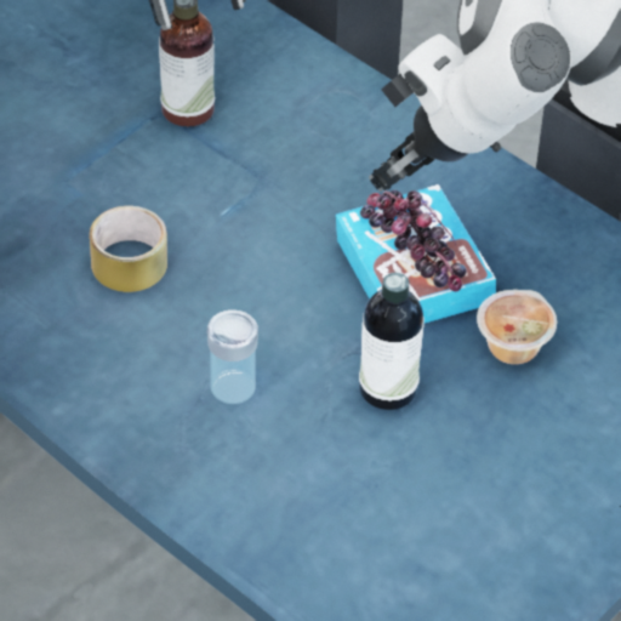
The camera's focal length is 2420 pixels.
The brown container at (197, 108) has a depth from the camera of 3.02 m.
The estimated depth of the dark bottle at (388, 320) from the camera is 2.64 m.
The image puts the clear blue container at (229, 389) at a depth of 2.73 m.
